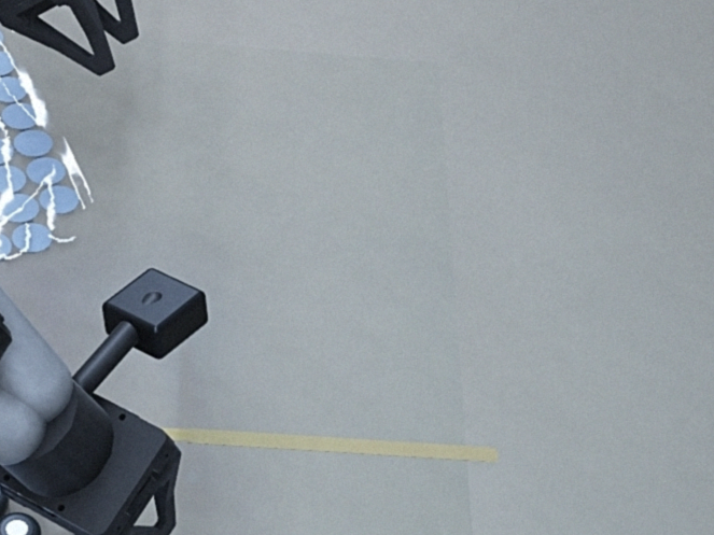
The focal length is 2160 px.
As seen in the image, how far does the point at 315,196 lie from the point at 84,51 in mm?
208

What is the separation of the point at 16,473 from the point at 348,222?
1.577 ft

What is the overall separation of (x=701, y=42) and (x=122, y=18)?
1.661 ft

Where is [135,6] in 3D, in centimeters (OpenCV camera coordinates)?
(-17.2, -20.3, 167.9)

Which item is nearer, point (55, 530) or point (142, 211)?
point (55, 530)

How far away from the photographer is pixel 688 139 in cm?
165.6

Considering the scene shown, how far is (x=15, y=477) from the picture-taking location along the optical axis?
3.719ft

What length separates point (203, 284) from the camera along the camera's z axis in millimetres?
1491

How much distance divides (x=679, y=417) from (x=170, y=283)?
43.9cm

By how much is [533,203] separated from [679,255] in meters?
0.11

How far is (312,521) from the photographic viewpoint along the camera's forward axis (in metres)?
1.37

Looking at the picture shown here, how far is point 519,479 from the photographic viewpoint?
4.628 ft

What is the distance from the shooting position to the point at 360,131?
161.4cm

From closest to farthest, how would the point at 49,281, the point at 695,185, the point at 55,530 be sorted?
the point at 55,530, the point at 49,281, the point at 695,185

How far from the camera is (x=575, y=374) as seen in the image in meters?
1.48

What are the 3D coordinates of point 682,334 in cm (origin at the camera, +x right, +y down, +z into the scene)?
(22.9, 4.7, 151.6)

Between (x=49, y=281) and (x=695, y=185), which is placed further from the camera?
(x=695, y=185)

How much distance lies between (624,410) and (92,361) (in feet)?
1.48

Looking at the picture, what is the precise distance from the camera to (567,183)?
1.61 m

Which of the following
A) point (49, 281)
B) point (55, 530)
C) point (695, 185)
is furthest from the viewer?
point (695, 185)

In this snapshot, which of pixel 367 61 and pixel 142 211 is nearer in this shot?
pixel 142 211

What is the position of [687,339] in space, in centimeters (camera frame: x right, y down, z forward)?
(23.3, 5.1, 151.4)

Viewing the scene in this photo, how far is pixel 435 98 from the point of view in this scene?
1.65 meters
